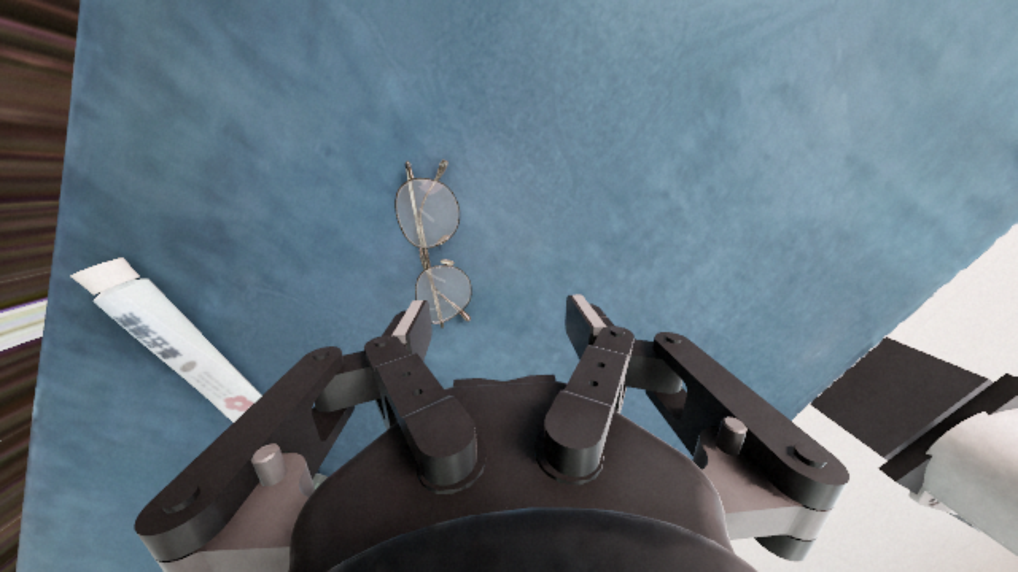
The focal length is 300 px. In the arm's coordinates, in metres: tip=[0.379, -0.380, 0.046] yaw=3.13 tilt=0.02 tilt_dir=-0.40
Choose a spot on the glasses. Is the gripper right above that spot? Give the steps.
Glasses: at (423, 220)
Going straight down, the gripper lands at: (497, 256)
Error right in the image ≈ -0.056 m
Error up in the image ≈ 0.036 m
Image right, in the arm's axes = (cos(yaw), sin(yaw)) = (cos(3.13), sin(3.13)) = (-1.000, 0.012)
Image up, in the arm's axes = (-sin(yaw), cos(yaw)) = (-0.012, -1.000)
Move = error right * image right + error up * image up = -0.056 * (-1.000, 0.012) + 0.036 * (-0.012, -1.000) = (0.056, -0.037) m
Target = tip + move = (0.379, -0.380) + (0.056, -0.037) = (0.435, -0.417) m
Length of the move = sqrt(0.056^2 + (-0.037)^2) = 0.067 m
Lined up (within 0.02 m)? 0.067 >= 0.02, so no
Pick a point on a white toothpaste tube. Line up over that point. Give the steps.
White toothpaste tube: at (140, 296)
Going straight down, the gripper lands at: (497, 256)
Error right in the image ≈ -0.294 m
Error up in the image ≈ -0.021 m
Image right, in the arm's axes = (cos(yaw), sin(yaw)) = (cos(3.13), sin(3.13)) = (-1.000, 0.012)
Image up, in the arm's axes = (-sin(yaw), cos(yaw)) = (-0.012, -1.000)
Move = error right * image right + error up * image up = -0.294 * (-1.000, 0.012) + (-0.021) * (-0.012, -1.000) = (0.294, 0.017) m
Target = tip + move = (0.379, -0.380) + (0.294, 0.017) = (0.673, -0.363) m
Length of the move = sqrt(0.294^2 + 0.017^2) = 0.294 m
Already lined up (within 0.02 m)? 0.294 >= 0.02, so no
